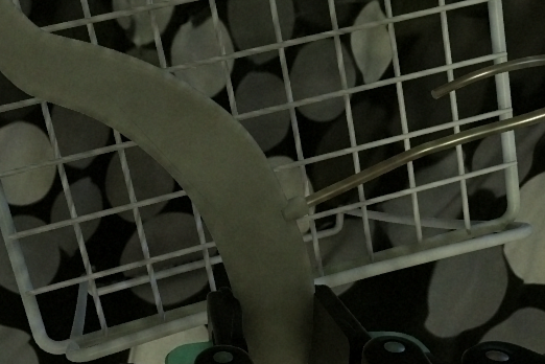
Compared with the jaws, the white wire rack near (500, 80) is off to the right.
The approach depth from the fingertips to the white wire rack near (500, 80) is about 14.0 cm.
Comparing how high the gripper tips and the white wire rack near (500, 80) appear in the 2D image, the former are lower.
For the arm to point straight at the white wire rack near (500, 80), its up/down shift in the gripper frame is 5.9 cm up.
